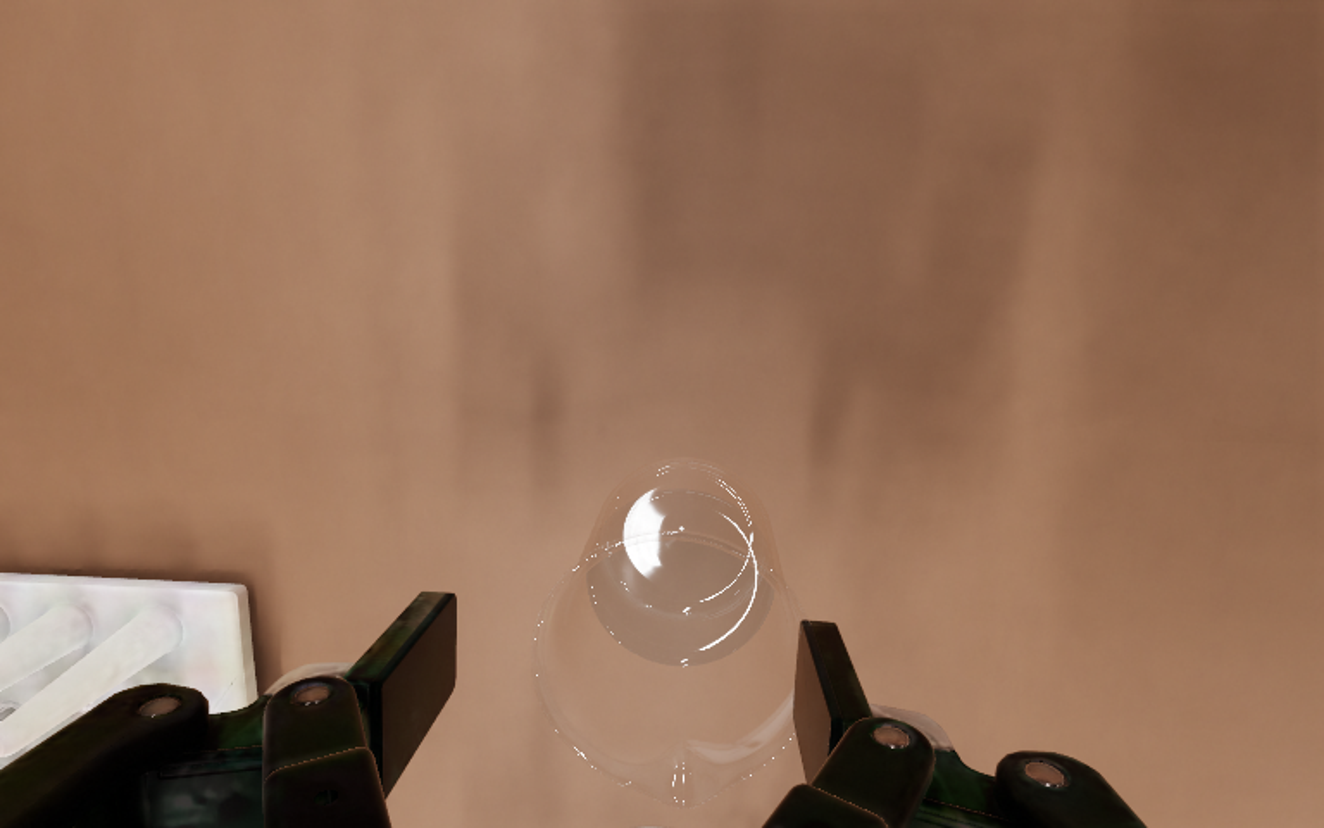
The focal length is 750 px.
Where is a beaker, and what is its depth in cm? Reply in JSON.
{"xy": [705, 673], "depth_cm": 19.1}
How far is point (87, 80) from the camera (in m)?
0.206
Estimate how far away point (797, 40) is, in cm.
19.4
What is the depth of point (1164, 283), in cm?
20.0
